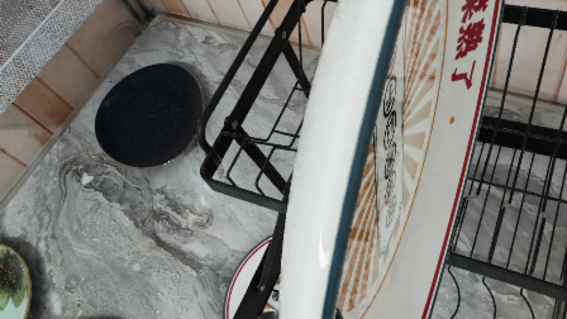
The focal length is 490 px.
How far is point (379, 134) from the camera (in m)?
0.141
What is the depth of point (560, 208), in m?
0.535
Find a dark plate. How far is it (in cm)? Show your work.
Pixel: (155, 106)
Edges: (110, 158), (192, 76)
Size in pixels = sqrt((192 - 110)^2 + (158 - 76)^2) = 116 px
Actual size ≈ 16.8 cm
Depth = focal length * actual size / size in pixels = 490 * 16.8 / 116 = 71.0 cm
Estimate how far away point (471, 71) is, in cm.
22.1
